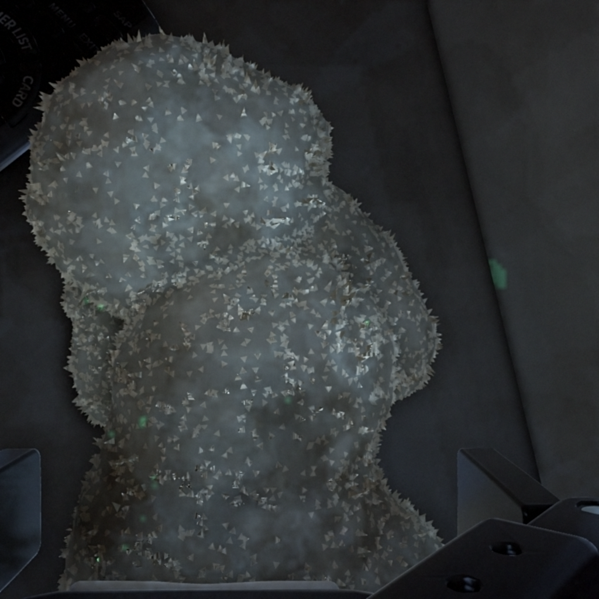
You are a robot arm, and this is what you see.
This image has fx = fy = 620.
Operator: How would you describe where the spot at pixel column 234, row 8 is, relative to the fingers, on all three gripper axes?
Robot: left by 1.2 centimeters, up by 13.9 centimeters and forward by 7.0 centimeters
Operator: Seen from my wrist camera, is the spot at pixel column 310, row 65 above or below my line, and how far?
Robot: up by 12.0 centimeters
Operator: How far ahead, along the approach direction, is the spot at pixel column 436, row 419 from the gripper fingers?
Robot: 5.5 centimeters
Operator: Which way, and how far, should the hand shift sideways to be centered on the spot at pixel column 436, row 419?
Robot: right by 5.3 centimeters
Operator: how far is the spot at pixel column 310, row 65 in front of gripper along the direction its pointing
Robot: 7.2 centimeters
Operator: The spot at pixel column 310, row 65 sits on which side of the fingers, left or right?
Robot: right
